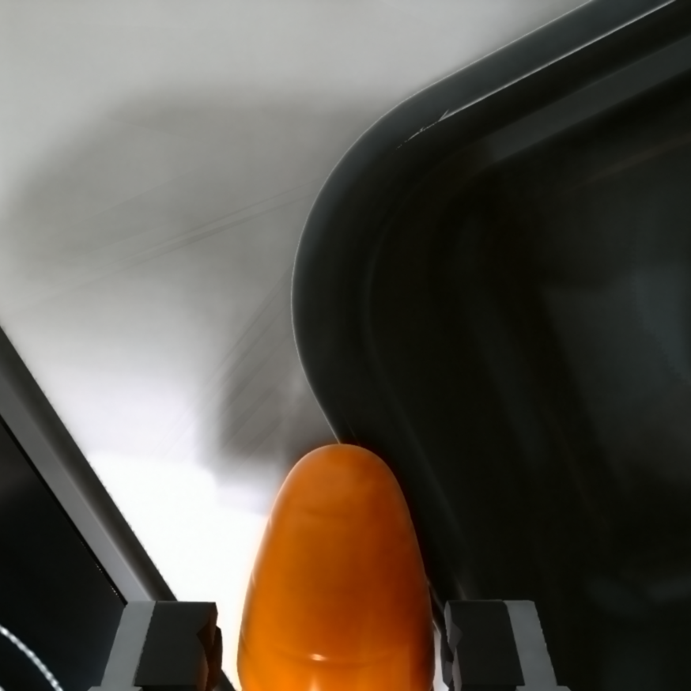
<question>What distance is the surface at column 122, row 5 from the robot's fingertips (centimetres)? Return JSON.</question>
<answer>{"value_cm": 10.7}</answer>
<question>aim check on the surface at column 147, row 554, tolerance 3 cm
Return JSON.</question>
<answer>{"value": false}</answer>
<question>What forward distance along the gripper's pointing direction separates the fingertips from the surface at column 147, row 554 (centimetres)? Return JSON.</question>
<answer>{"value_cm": 2.4}</answer>
